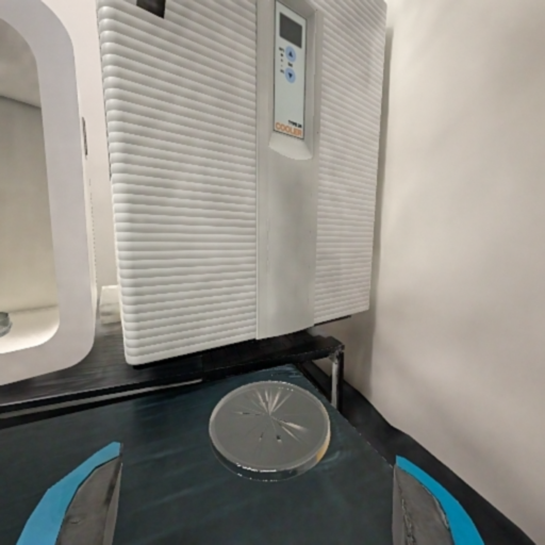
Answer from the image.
Input: Guess how far the petri dish at (282, 424) is from the lens. Report lengths in centimetres. Digits only.
Output: 19.2
Input: Before I do anything, I need to know how wide the petri dish at (282, 424) is. Report lengths in centimetres. Digits only.
Output: 9.2
